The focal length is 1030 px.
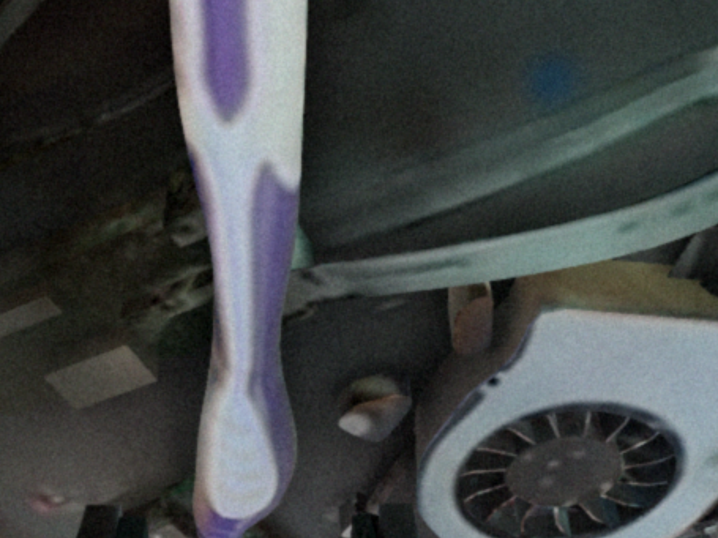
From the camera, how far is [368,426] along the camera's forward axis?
152mm

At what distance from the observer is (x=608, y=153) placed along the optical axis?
0.418ft

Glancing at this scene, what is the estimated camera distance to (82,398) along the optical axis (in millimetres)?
137

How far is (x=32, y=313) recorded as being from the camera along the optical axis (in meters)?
0.128

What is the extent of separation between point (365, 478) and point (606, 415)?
0.136 ft

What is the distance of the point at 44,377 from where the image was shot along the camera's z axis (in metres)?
0.134

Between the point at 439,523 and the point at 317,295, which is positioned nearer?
the point at 317,295

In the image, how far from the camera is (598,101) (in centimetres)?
12.2

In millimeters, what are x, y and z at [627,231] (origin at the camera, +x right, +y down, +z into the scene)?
(27, -4, 107)

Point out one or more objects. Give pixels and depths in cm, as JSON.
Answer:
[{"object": "cooling fan", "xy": [529, 444], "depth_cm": 14.7}]

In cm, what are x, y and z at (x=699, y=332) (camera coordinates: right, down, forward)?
(4.2, 0.8, 13.1)

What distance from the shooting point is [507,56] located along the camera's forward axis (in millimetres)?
118

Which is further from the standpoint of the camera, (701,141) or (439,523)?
(439,523)

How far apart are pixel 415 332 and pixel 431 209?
0.022 meters

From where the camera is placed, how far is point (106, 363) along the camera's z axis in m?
0.133

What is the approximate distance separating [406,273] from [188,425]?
5.6 cm

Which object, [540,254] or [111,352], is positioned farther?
[111,352]

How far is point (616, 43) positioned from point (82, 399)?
0.081m
